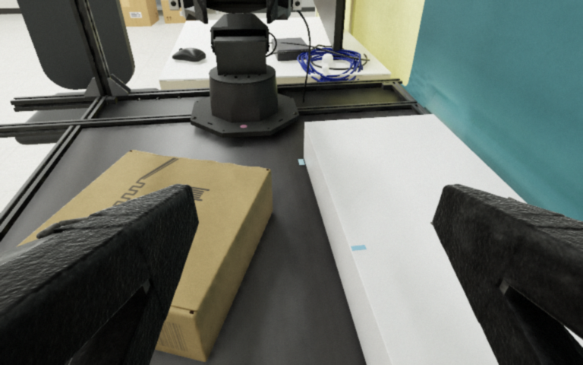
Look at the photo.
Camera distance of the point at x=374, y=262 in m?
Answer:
roughly 0.329 m
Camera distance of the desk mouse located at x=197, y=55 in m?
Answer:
roughly 1.147 m
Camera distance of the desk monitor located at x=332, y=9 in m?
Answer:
roughly 1.128 m
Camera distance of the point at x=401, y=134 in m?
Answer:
roughly 0.526 m
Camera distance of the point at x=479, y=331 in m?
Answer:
roughly 0.273 m
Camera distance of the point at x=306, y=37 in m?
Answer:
roughly 1.417 m
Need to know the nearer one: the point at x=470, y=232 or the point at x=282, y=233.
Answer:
the point at x=470, y=232
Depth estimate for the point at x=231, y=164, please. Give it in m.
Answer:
roughly 0.456 m
